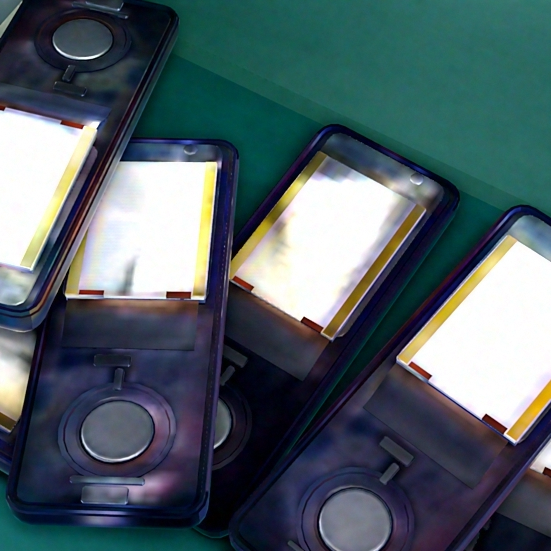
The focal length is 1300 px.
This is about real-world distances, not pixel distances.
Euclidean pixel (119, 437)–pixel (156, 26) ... 13.3 cm
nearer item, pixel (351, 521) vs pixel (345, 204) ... pixel (351, 521)
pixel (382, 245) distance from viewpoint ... 35.0 cm
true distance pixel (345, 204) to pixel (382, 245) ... 1.6 cm
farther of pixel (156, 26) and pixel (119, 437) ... pixel (156, 26)
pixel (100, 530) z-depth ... 32.9 cm
